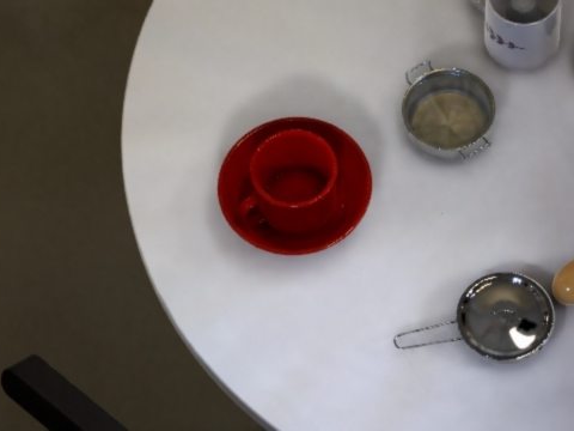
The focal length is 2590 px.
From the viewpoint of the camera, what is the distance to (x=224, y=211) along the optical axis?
2.719 m

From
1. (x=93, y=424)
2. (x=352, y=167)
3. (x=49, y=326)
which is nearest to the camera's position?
(x=93, y=424)

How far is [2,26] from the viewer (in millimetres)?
3766

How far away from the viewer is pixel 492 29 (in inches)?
109.99

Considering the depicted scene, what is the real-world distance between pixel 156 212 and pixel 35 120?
0.940 meters

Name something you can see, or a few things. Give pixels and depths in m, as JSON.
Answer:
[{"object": "lid", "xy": [490, 321], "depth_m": 2.677}, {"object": "open steel pot", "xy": [447, 127], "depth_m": 2.811}, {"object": "red cup", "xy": [284, 192], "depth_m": 2.782}]

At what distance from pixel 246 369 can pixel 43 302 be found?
91.4 cm

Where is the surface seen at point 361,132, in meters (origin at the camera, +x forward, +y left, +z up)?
(2.816, -0.081, 0.090)

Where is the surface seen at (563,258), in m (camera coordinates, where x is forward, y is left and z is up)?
(2.734, -0.292, -0.045)

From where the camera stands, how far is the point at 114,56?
3.731 meters

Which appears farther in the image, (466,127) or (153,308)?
(153,308)

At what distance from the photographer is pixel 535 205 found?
2.764 m

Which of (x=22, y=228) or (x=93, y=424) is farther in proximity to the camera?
(x=22, y=228)

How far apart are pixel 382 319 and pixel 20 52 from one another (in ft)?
3.901

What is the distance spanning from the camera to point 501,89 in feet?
9.283

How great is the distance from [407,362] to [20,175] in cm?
110.5

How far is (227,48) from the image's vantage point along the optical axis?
113.14 inches

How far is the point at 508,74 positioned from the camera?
2.837 m
